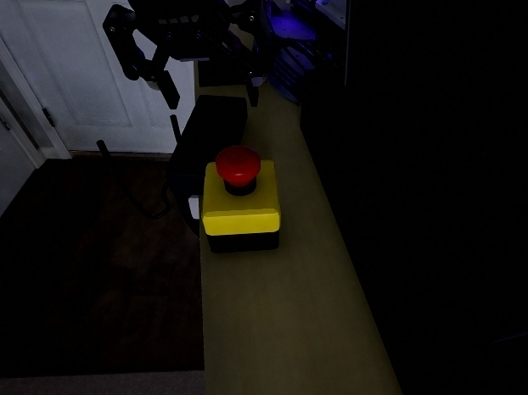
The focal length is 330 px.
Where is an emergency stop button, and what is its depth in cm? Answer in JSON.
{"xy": [230, 213], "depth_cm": 27.6}
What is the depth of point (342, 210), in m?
0.321
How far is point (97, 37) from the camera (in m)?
1.459
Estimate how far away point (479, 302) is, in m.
0.184
